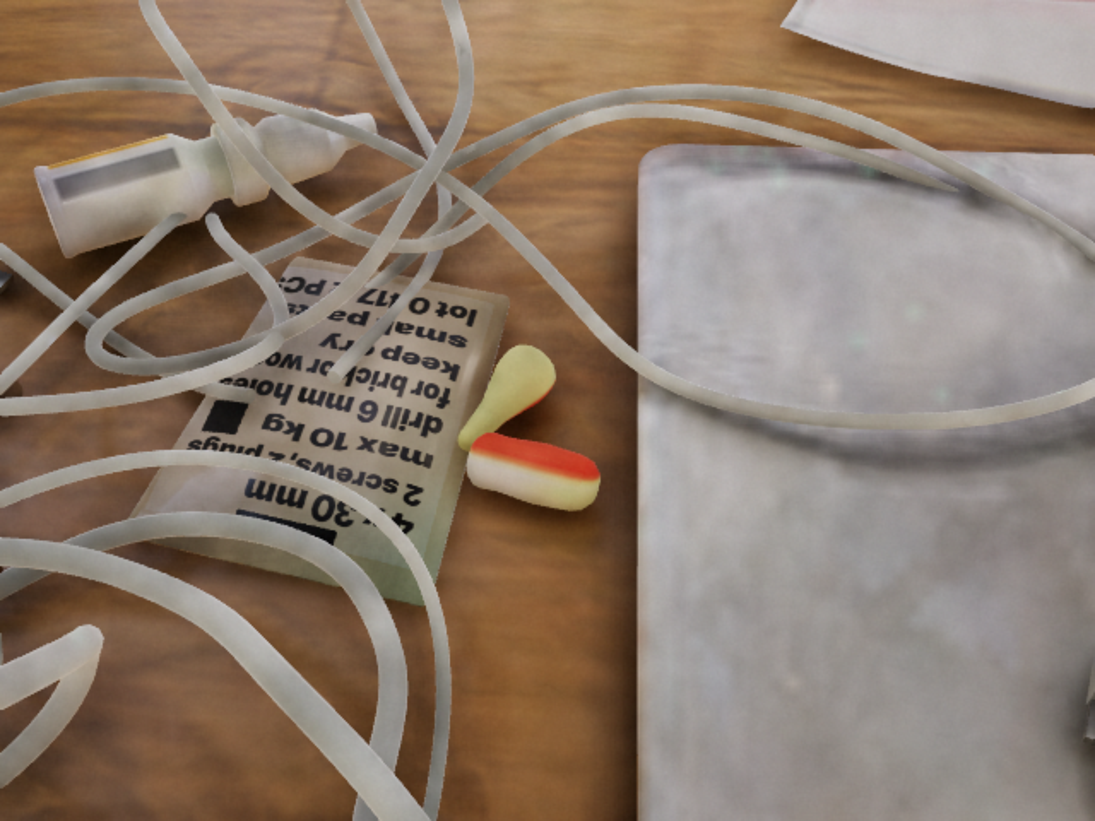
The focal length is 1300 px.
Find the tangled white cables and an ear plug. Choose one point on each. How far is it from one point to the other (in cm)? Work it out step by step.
Tangled white cables: pixel (219, 363), depth ~ 23.5 cm
Ear plug: pixel (498, 404), depth ~ 25.1 cm
Difference in the image plane ~ 5.0 cm
Depth difference = 25.1 - 23.5 = 1.6 cm
Straight-line distance = sqrt(difference in the image plane**2 + depth difference**2) = sqrt(5.0**2 + 1.6**2) = 5.2 cm
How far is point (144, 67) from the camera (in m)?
0.343
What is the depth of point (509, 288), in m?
0.285
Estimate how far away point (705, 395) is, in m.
0.241
